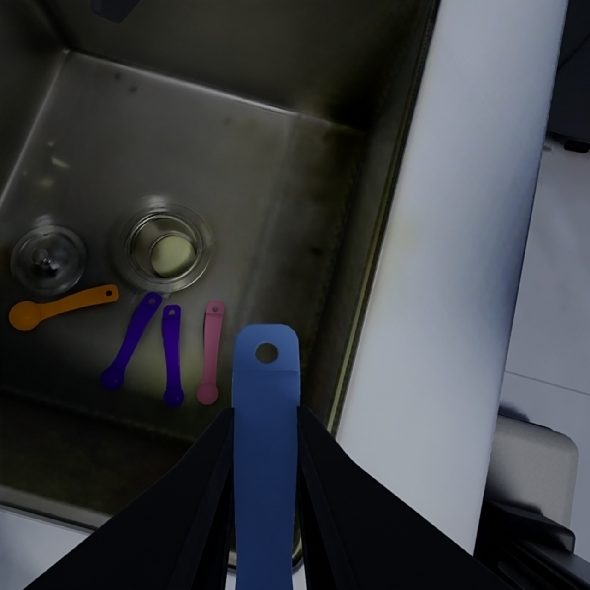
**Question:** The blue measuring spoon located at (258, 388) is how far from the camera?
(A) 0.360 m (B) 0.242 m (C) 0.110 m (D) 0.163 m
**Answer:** (C) 0.110 m

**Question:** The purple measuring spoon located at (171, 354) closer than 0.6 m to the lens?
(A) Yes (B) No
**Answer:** (A) Yes

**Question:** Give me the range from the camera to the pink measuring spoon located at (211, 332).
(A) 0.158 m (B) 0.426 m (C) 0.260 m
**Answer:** (B) 0.426 m

